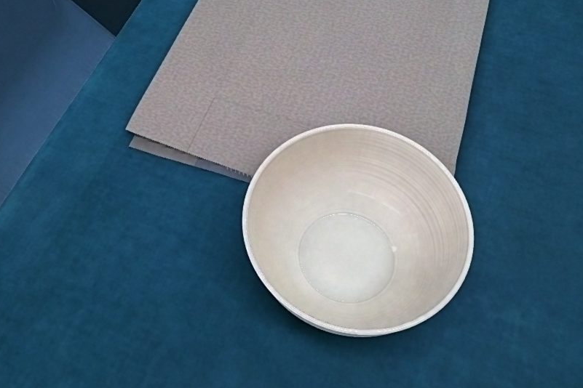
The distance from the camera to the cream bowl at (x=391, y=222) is 36.6 cm.
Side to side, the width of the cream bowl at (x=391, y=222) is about 11.7 cm.
